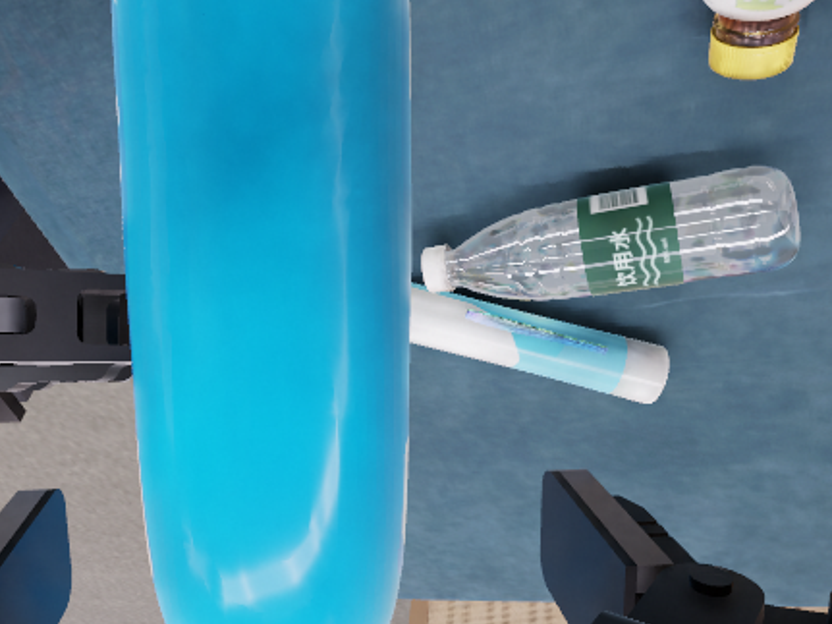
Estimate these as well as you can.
For the blue detergent bottle at (284,408) and the clear bottle at (566,238), which is farther from the camera?

clear bottle

i wonder if the clear bottle at (566,238) is wider than 30 millimeters

Yes

